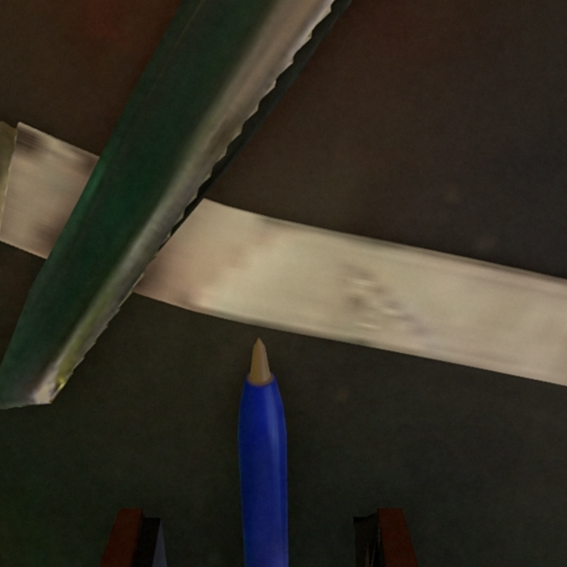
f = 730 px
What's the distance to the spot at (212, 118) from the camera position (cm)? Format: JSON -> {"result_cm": 9.1}
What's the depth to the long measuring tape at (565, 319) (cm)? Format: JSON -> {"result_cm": 11.5}
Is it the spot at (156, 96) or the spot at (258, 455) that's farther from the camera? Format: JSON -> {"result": "spot at (258, 455)"}
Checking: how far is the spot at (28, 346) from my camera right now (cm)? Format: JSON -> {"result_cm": 11.1}
